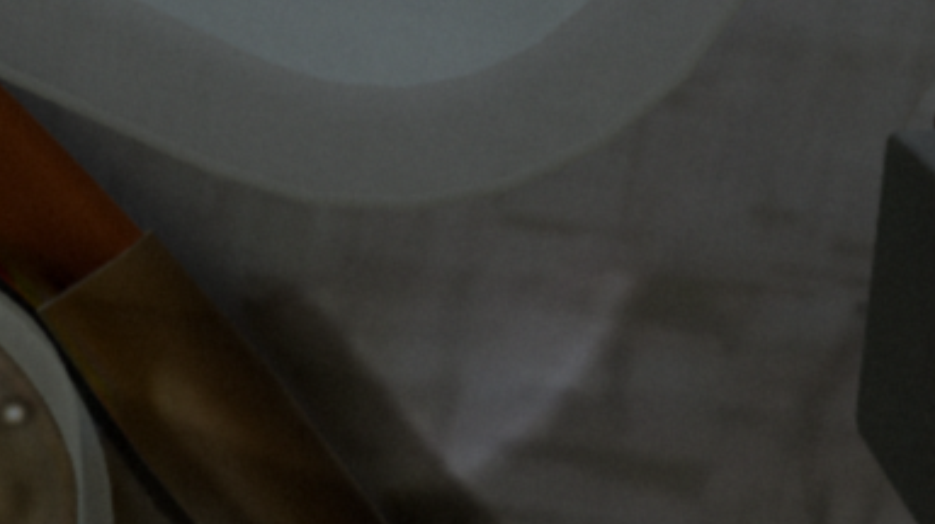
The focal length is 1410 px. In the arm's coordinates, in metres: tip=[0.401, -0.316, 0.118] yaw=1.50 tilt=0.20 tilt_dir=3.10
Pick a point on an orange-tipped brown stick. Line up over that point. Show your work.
Orange-tipped brown stick: at (263, 469)
Going straight down, the gripper lands at: (361, 204)
Offset right in the picture ≈ -0.011 m
Offset up in the picture ≈ -0.036 m
Picture right, in the arm's axes = (cos(yaw), sin(yaw)) = (cos(1.50), sin(1.50)) = (0.071, 0.997)
Picture up, in the arm's axes = (-sin(yaw), cos(yaw)) = (-0.997, 0.071)
Move = offset right × picture right + offset up × picture up = -0.011 × (0.071, 0.997) + (-0.036) × (-0.997, 0.071) = (0.035, -0.014) m
New position = tip + move = (0.401, -0.316) + (0.035, -0.014) = (0.436, -0.330) m
Length of the move = √(0.035² + (-0.014)²) = 0.038 m
Lined up already (within 0.02 m)? 0.038 ≥ 0.02, so no
